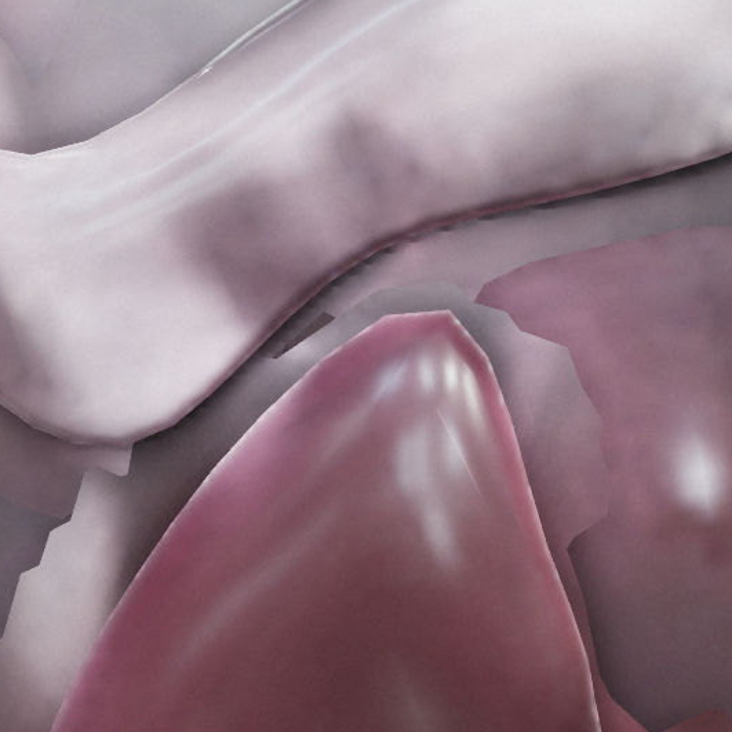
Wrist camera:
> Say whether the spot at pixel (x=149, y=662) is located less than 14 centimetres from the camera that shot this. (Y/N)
Y
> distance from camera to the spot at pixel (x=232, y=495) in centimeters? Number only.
8.2
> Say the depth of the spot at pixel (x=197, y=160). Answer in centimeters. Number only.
8.0
